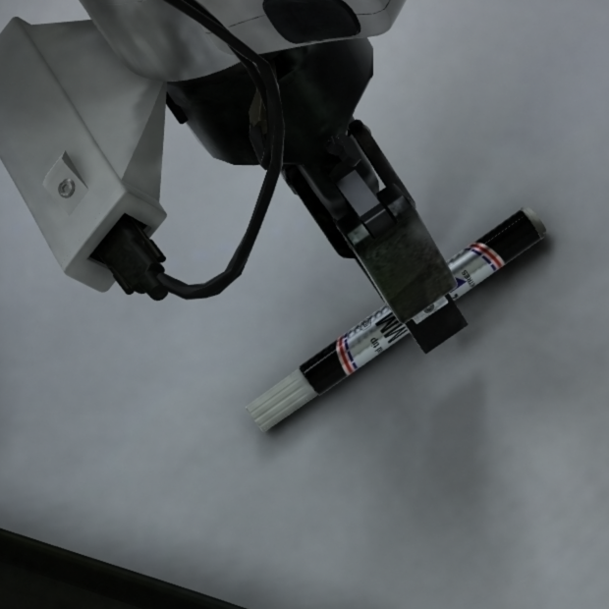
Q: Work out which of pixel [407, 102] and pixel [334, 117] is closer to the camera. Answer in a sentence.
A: The nearer one is pixel [334, 117].
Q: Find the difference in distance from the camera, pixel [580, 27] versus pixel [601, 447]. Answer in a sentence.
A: Pixel [580, 27] is farther by 15.7cm.
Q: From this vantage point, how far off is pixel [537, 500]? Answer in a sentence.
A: It's roughly 89.6cm from the lens.
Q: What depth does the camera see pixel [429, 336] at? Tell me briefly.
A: 94.2cm or so.
